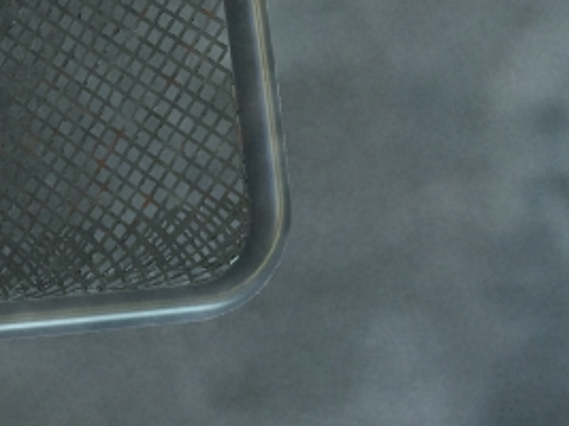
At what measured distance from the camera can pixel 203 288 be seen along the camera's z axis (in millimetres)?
350

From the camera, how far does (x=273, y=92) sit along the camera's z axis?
358 millimetres

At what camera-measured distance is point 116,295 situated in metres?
0.344

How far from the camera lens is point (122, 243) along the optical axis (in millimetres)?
383

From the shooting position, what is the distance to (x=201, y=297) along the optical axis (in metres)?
0.349

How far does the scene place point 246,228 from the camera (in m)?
0.359

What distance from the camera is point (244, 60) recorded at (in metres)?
0.359
